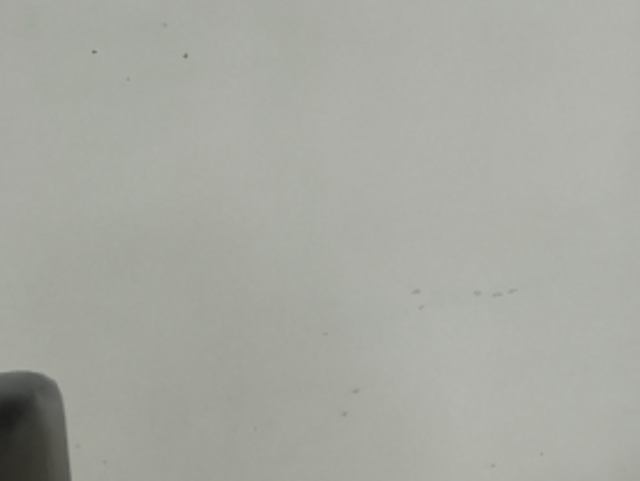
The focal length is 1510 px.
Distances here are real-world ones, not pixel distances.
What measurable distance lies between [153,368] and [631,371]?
21.1cm

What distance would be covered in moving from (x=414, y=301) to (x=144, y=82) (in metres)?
0.145

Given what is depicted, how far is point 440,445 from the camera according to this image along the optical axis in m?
0.625

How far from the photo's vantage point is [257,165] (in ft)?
1.787

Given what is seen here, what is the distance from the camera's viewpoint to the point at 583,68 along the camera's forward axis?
57.4 cm

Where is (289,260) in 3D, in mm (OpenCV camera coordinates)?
(-11, 7, 565)

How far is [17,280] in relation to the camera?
532mm

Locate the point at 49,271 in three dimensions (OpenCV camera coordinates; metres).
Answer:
(-0.094, 0.011, 0.535)

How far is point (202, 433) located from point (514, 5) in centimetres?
20.0

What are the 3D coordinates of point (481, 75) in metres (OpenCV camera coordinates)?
(0.060, -0.062, 0.561)

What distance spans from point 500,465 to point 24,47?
10.78 inches

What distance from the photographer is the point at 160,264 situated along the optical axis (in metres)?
0.548

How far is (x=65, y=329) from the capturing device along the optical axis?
54.6cm

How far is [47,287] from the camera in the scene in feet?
1.761

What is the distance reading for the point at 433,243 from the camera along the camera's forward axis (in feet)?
1.915

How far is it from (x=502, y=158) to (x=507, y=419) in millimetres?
119

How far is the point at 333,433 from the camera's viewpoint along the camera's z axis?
23.78 inches
